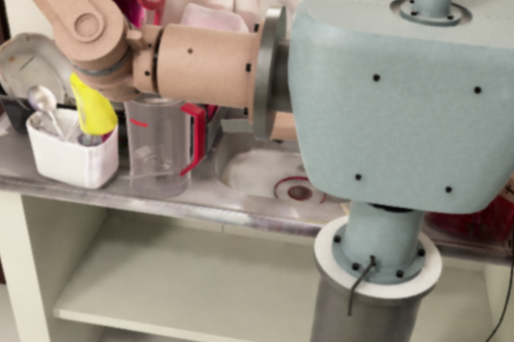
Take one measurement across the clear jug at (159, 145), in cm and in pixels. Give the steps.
True size ≈ 15.7 cm
Edge pixels: (129, 145), (204, 145)
Size in the image = 204 - 129 = 75 px
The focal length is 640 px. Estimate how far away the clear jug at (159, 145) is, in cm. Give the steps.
Depth = focal length · true size / size in the image = 640 · 15.7 / 75 = 134.0 cm
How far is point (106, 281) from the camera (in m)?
1.833
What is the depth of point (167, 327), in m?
1.708
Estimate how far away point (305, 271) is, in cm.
191.3
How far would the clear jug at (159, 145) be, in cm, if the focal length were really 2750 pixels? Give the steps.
Depth = focal length · true size / size in the image = 2750 · 15.7 / 75 = 575.7 cm
